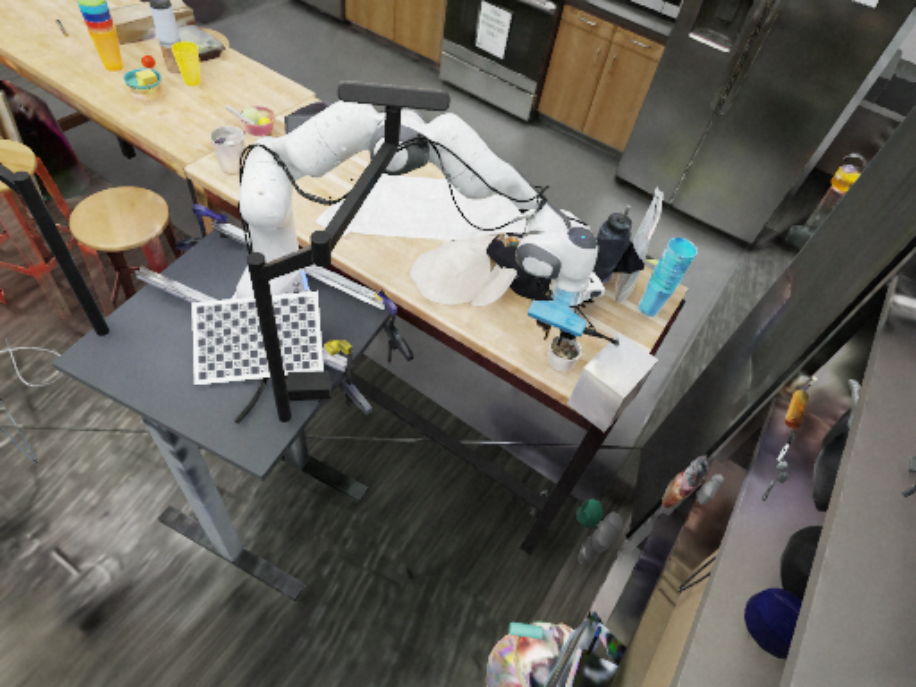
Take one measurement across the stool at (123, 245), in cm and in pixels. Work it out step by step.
Actual size ≈ 34.3 cm
Edges: (86, 261), (173, 225)
Apparent size = √((173 - 86)² + (261 - 225)²) = 94 px
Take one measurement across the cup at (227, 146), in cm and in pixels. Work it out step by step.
Actual size ≈ 14.2 cm
Edges: (227, 127), (227, 173)
Apparent size = 173 - 127 = 46 px
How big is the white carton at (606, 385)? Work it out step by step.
Actual size ≈ 22.0 cm
Edges: (583, 416), (637, 345)
Apparent size = √((637 - 583)² + (416 - 345)²) = 89 px
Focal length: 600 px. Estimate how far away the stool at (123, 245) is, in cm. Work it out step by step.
Depth = focal length · actual size / apparent size = 600 · 34.3 / 94 = 218.9 cm
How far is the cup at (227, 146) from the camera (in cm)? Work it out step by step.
Depth = focal length · actual size / apparent size = 600 · 14.2 / 46 = 185.2 cm
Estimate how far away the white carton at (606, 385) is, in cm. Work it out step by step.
Depth = focal length · actual size / apparent size = 600 · 22.0 / 89 = 148.3 cm
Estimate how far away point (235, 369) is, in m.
1.420
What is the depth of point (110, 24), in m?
2.067
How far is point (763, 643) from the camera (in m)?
1.030
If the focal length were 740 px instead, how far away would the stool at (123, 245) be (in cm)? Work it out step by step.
Depth = focal length · actual size / apparent size = 740 · 34.3 / 94 = 270.0 cm
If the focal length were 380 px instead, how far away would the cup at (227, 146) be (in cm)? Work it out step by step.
Depth = focal length · actual size / apparent size = 380 · 14.2 / 46 = 117.3 cm
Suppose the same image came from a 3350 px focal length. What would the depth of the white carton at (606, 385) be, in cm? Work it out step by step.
Depth = focal length · actual size / apparent size = 3350 · 22.0 / 89 = 828.1 cm
